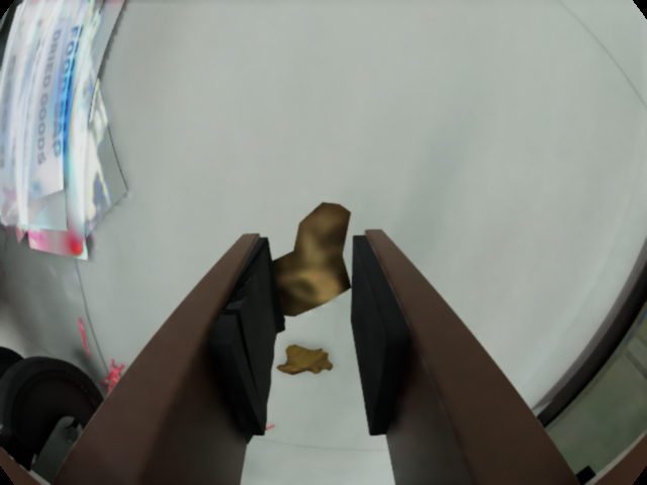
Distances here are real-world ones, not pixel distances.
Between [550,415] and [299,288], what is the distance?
0.607 meters

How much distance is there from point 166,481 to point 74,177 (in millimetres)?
255

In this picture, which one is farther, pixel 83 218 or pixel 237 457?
pixel 83 218

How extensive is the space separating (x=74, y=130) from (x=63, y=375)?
0.294 metres

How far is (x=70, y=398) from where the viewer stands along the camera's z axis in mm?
196

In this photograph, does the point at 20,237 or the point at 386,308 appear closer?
the point at 386,308

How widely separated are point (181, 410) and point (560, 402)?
619mm

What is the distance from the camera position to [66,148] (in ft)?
0.474

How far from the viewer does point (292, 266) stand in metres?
0.070

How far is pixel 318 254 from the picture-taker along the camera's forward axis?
7.0cm

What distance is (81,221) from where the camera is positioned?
0.171 m

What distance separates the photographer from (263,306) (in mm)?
52

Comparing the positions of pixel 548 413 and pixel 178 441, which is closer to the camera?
pixel 178 441

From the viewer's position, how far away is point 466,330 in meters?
0.028

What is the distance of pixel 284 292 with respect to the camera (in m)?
0.070

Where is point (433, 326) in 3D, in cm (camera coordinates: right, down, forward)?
(1.3, 1.0, 2.9)

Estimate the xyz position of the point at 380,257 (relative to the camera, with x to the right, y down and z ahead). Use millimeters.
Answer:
(10, 3, 48)
